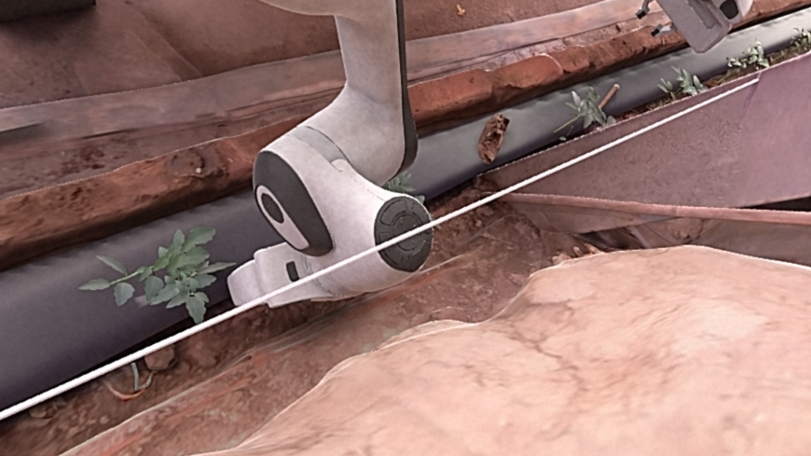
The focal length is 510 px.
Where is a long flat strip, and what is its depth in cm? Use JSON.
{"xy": [143, 118], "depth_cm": 73.8}
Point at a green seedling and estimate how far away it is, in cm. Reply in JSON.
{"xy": [170, 257], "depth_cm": 53.6}
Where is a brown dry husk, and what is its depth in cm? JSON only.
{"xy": [489, 141], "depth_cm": 87.5}
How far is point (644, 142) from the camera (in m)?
0.603
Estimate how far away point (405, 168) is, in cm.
54.7
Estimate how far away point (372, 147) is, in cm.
48.9
